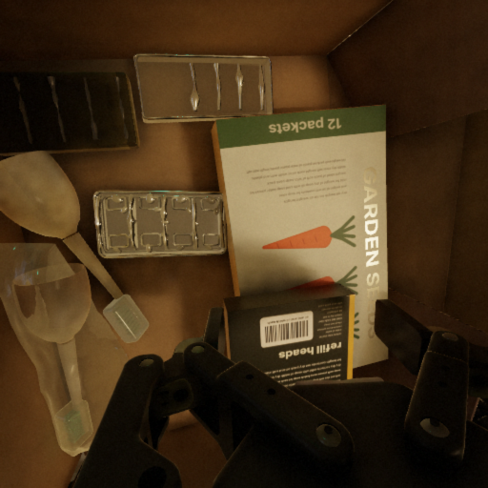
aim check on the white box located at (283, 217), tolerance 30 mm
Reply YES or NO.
NO

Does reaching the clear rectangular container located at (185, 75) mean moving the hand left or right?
Left

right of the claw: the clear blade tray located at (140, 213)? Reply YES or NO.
NO

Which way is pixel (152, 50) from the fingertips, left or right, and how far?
Left: 85 mm

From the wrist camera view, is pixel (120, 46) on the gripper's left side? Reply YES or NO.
YES

